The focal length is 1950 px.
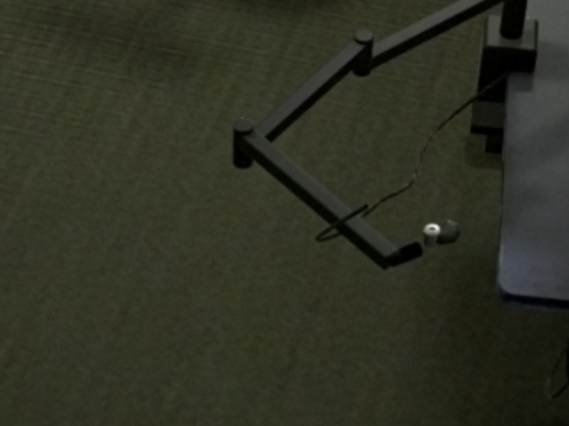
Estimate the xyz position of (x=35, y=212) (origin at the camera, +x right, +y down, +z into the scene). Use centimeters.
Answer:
(-42.9, -0.1, 335.0)

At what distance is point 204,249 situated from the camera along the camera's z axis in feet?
10.819

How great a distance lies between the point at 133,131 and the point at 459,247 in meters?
0.629

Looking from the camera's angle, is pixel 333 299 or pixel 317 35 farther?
pixel 317 35

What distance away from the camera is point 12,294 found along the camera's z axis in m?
3.216

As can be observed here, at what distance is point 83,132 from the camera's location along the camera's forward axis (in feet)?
11.455

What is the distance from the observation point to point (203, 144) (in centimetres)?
347.8

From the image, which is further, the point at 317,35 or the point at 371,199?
the point at 317,35

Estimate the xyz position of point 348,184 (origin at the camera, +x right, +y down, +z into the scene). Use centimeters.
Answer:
(11.1, -4.9, 341.5)

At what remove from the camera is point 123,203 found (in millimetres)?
3369

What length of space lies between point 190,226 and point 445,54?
0.651 metres

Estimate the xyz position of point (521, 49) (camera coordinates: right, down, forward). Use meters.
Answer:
(0.301, -0.207, 2.485)

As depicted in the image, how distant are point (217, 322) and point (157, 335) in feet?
0.336

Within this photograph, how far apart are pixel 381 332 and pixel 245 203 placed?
0.366 metres

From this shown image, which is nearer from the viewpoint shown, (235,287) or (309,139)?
(235,287)

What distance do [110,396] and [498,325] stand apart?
64.4cm

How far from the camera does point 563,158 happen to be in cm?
240.3

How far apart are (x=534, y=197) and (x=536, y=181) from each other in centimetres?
2.7

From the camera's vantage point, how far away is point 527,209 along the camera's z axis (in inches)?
92.21

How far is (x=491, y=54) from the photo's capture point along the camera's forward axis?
2.492m

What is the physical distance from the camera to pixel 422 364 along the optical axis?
3134 mm
